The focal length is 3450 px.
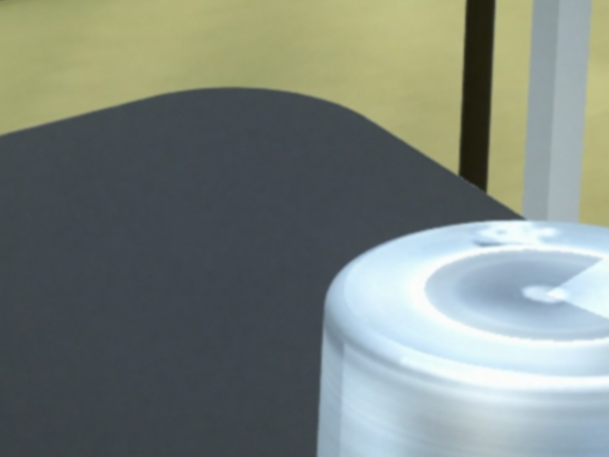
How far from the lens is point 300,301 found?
993 millimetres

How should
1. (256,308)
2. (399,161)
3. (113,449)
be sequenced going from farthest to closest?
1. (399,161)
2. (256,308)
3. (113,449)

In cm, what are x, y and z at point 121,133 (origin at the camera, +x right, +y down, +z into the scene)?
(-5.8, -3.0, 109.3)

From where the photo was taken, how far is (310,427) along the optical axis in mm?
928

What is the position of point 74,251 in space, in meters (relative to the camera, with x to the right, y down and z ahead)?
(-0.068, 0.007, 1.019)

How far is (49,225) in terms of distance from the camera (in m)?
1.034

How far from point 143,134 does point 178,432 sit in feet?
0.617

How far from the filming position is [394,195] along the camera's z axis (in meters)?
1.056

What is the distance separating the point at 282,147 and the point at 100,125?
60mm

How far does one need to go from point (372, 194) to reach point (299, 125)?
0.054 m

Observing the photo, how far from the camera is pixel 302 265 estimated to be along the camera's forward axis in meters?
1.013

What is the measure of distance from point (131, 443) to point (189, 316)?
7.3cm

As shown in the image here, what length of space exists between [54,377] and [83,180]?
4.93 inches

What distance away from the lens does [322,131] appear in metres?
1.097

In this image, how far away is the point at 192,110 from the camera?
1.109 m

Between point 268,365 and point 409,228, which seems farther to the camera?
point 409,228

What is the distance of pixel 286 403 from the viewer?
3.084 feet

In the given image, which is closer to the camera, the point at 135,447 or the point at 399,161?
the point at 135,447

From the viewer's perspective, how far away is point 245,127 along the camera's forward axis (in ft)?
3.604

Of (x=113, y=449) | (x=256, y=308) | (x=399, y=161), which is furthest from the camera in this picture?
(x=399, y=161)

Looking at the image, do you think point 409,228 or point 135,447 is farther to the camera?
point 409,228

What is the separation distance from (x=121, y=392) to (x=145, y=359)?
20mm

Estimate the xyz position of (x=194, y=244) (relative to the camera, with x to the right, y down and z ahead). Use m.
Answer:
(-0.033, 0.005, 1.025)
